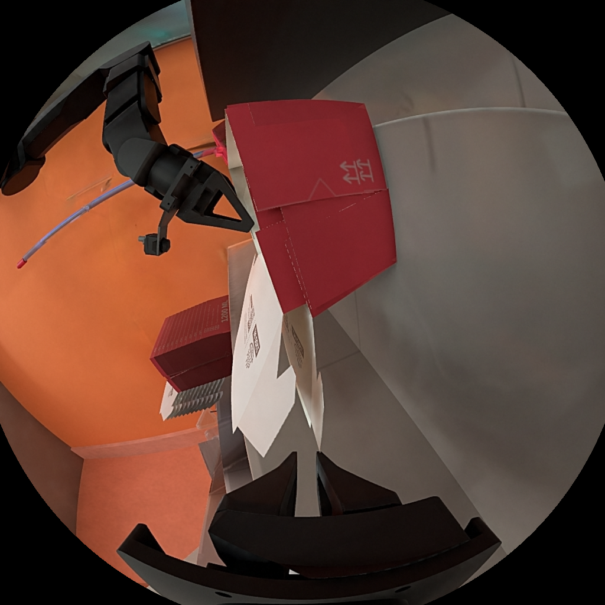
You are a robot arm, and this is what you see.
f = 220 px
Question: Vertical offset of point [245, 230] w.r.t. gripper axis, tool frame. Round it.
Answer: A correction of 19cm up.

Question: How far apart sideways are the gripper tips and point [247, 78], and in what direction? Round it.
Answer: Probably 8cm left.

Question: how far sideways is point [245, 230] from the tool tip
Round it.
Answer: 7cm left or so.

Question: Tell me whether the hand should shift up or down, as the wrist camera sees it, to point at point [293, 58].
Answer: Up, in its own frame.

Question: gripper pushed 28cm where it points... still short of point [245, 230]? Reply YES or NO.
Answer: NO.

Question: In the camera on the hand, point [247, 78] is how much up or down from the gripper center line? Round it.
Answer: That's 40cm up, gripper frame.

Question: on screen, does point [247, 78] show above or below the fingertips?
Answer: Point [247, 78] appears above the fingertips in the picture.

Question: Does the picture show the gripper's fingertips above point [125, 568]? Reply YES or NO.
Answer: YES.

